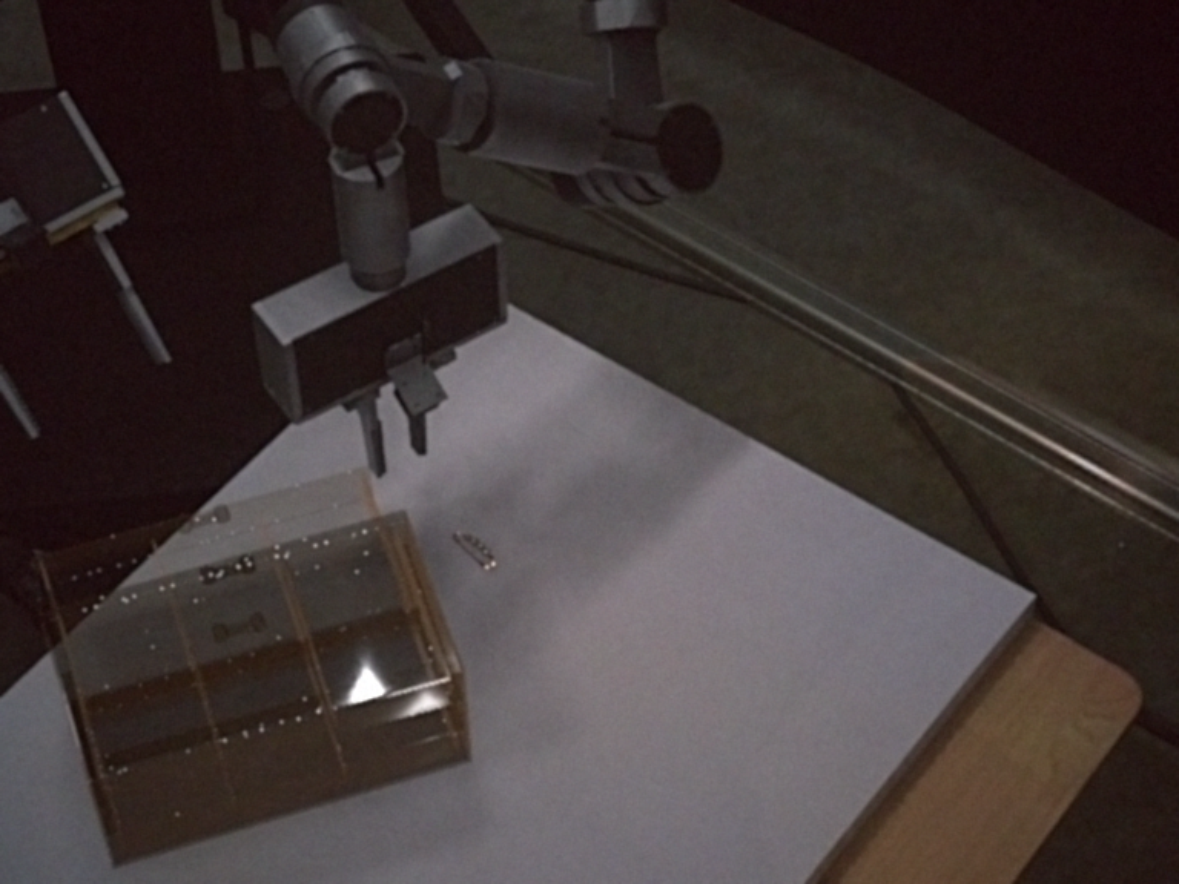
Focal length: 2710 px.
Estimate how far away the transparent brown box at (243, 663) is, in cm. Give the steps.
Actual span ~ 23.4 cm
Edges: (67, 714), (440, 607)
Span in the image = sqrt((440 - 67)**2 + (714 - 607)**2) = 388 px
Depth = focal length * actual span / span in the image = 2710 * 23.4 / 388 = 163.4 cm
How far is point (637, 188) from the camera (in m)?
1.800
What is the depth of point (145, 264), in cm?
236.8
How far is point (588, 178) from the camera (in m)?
1.826
